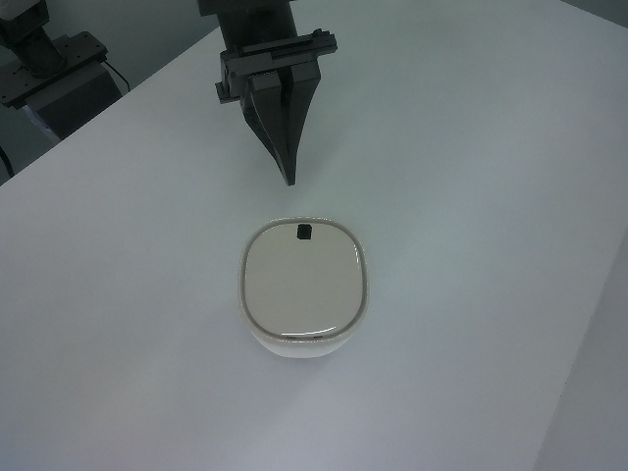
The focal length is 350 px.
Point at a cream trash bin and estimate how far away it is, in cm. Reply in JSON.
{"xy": [291, 261], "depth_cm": 34.8}
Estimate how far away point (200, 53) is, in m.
0.67
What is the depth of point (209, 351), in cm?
44.4
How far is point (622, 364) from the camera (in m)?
0.46
